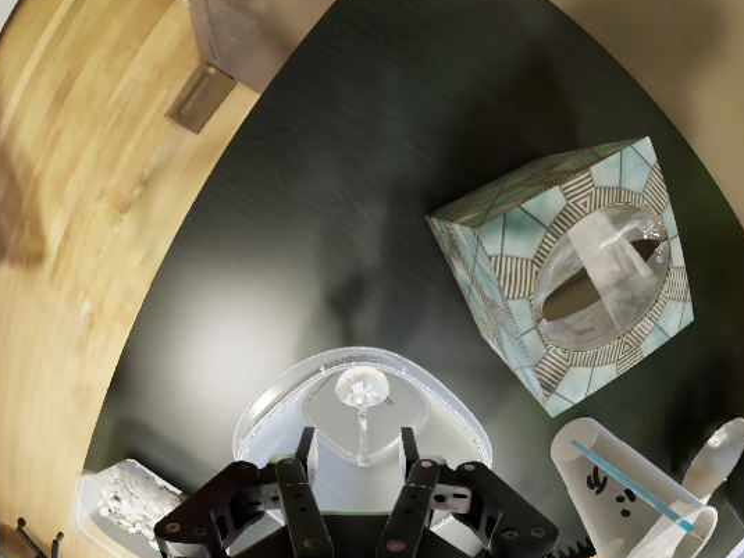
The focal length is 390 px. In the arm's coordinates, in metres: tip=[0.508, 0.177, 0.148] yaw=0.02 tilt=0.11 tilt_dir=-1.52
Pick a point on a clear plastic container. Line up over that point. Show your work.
Clear plastic container: at (117, 551)
Where the gripper would land: (359, 391)
Gap right in the image ≈ -0.279 m
Gap up in the image ≈ -0.234 m
Image right, in the arm's axes = (cos(yaw), sin(yaw)) = (cos(0.02), sin(0.02)) = (1.000, 0.020)
Image up, in the arm's axes = (-sin(yaw), cos(yaw)) = (-0.020, 1.000)
Move = gap right × image right + gap up × image up = -0.279 × (1.000, 0.020) + (-0.234) × (-0.020, 1.000) = (-0.274, -0.240) m
Goal = tip + move = (0.508, 0.177) + (-0.274, -0.240) = (0.234, -0.063) m
Distance to move = √((-0.274)² + (-0.240)²) = 0.364 m
Lined up already (within 0.02 m)? 0.364 ≥ 0.02, so no
